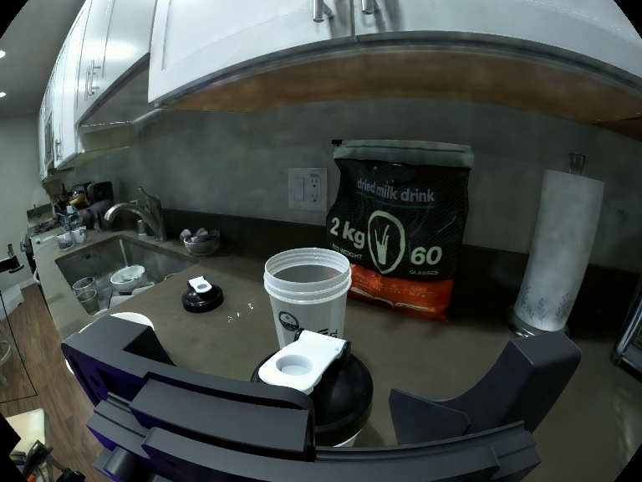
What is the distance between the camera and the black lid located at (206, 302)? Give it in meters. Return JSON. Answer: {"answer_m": 0.491}
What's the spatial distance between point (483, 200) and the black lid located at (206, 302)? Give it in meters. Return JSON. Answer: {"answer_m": 0.639}
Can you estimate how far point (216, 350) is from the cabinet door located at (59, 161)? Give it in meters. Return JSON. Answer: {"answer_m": 1.746}
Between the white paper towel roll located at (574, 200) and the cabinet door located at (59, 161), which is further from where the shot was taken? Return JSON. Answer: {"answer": "cabinet door"}
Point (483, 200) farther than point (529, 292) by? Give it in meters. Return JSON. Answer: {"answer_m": 0.137}
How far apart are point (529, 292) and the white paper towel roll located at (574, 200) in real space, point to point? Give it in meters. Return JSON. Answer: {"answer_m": 0.187}
